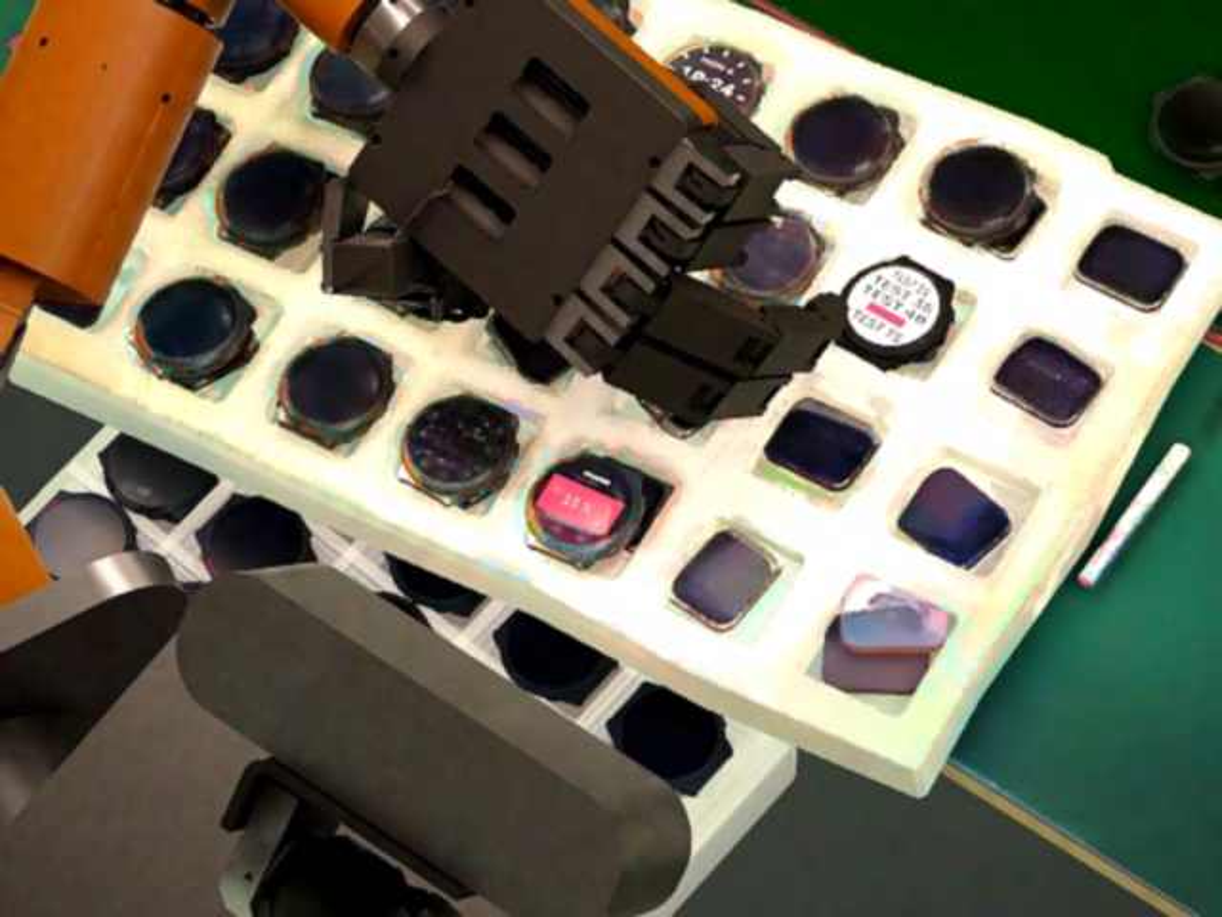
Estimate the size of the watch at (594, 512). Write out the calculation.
Actual span ≈ 5.6 cm
Opposite edges: (531, 485), (638, 532)
Span in the image = √((638 − 531)² + (532 − 485)²) = 117 px
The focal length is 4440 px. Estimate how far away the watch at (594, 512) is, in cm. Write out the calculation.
Distance = focal length × actual span ÷ span in the image = 4440 × 5.6 ÷ 117 = 212.5 cm
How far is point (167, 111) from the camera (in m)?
2.009
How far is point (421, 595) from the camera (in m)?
2.176
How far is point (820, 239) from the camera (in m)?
2.099
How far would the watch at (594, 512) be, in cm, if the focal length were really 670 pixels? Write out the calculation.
Distance = focal length × actual span ÷ span in the image = 670 × 5.6 ÷ 117 = 32.1 cm
